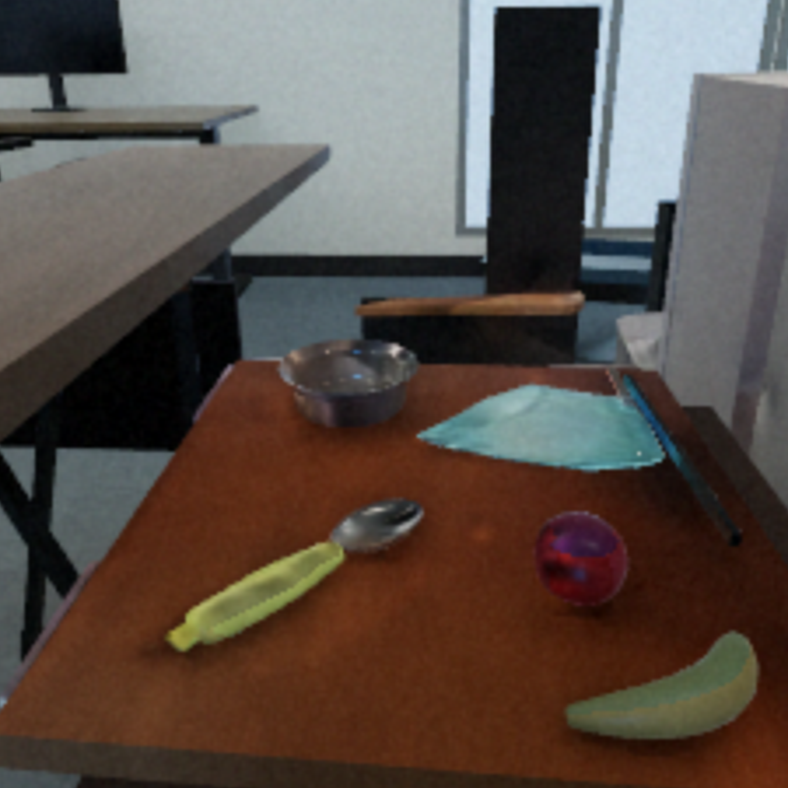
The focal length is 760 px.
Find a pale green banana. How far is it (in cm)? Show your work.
Location: (709, 684)
Opposite edges: (601, 735), (755, 666)
Size in the image = √((755 − 601)² + (735 − 666)²) = 169 px
Physical size ≈ 6.6 cm
Depth = focal length × physical size / size in the image = 760 × 6.6 / 169 = 29.7 cm
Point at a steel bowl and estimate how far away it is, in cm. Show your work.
Location: (323, 383)
Opposite edges: (290, 383), (406, 383)
Size in the image = 406 − 290 = 116 px
Physical size ≈ 8.7 cm
Depth = focal length × physical size / size in the image = 760 × 8.7 / 116 = 57.0 cm
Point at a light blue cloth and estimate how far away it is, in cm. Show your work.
Location: (530, 411)
Opposite edges: (459, 414), (658, 440)
Size in the image = √((658 − 459)² + (440 − 414)²) = 201 px
Physical size ≈ 13.3 cm
Depth = focal length × physical size / size in the image = 760 × 13.3 / 201 = 50.3 cm
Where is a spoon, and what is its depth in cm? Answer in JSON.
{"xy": [404, 520], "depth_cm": 41.2}
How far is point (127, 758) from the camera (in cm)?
29.0
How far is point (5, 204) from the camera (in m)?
0.427
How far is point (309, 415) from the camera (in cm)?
52.7
